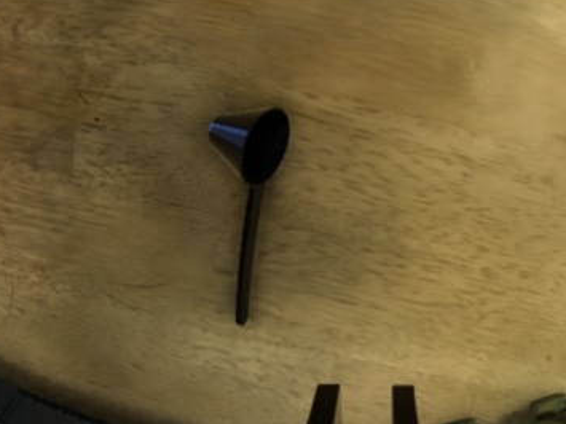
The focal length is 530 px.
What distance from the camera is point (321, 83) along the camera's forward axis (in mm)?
228

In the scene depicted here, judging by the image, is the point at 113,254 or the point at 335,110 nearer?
the point at 335,110

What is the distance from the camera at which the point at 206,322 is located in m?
0.27

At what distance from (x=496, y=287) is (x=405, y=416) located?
133 mm

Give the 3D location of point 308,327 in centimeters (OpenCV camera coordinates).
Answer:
(1.2, 5.9, 26.4)

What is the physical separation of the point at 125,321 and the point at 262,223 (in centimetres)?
10.1

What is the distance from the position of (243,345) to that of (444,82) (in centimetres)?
16.6

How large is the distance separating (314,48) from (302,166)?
0.05m

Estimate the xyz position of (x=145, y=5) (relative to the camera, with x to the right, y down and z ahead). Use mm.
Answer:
(-67, -96, 231)

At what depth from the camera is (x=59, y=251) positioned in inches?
10.97

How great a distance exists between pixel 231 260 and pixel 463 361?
13.0cm

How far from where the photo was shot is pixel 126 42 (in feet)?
0.78

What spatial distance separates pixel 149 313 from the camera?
27.9 cm

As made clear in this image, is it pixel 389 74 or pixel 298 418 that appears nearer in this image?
pixel 389 74

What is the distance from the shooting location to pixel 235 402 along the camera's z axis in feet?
0.94

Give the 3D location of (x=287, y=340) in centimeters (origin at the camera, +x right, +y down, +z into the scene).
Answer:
(0.2, 6.6, 26.8)

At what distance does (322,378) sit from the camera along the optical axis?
27.2cm

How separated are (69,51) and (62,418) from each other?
0.651 ft

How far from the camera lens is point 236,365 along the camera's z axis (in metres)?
0.28

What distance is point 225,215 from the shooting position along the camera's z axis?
0.834 feet
